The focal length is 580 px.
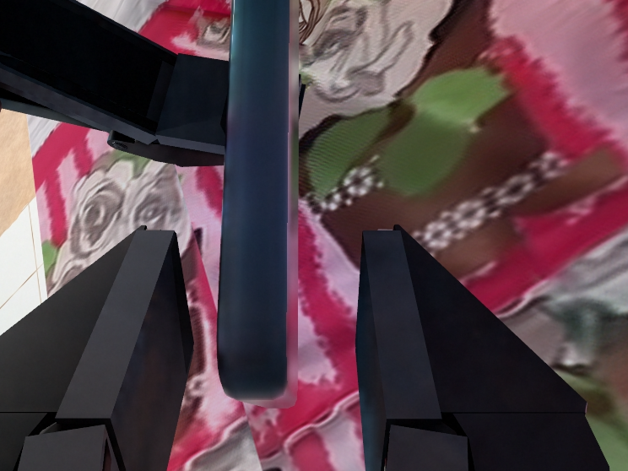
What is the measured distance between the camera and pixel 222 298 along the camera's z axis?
0.236 ft

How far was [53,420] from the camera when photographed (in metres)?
0.07

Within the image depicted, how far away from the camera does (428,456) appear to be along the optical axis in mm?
60

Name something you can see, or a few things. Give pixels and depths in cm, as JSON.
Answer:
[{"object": "black smartphone", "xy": [251, 112], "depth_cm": 7.9}]

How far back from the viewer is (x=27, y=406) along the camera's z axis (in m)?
0.07

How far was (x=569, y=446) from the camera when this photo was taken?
61 mm

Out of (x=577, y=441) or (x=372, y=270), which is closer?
(x=577, y=441)

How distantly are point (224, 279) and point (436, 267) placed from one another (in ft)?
0.10

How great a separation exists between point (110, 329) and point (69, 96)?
99mm

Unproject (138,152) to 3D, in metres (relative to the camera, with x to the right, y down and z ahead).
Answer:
(-0.054, -0.026, 0.181)

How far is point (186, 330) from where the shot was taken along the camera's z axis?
0.10 m

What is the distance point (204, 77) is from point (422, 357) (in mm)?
124

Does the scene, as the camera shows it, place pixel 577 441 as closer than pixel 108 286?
Yes

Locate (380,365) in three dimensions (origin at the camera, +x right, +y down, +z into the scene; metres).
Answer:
(0.008, 0.015, 0.070)

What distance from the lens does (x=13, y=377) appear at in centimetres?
6.8

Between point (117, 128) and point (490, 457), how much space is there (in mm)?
138

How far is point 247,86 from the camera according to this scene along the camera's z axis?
0.263ft
